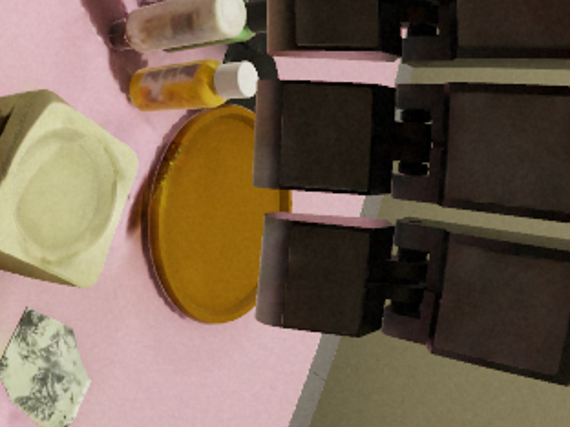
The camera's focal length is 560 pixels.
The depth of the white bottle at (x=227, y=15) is 32.8 cm.
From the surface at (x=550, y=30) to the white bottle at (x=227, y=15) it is 24.8 cm.
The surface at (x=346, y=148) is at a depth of 14.0 cm.
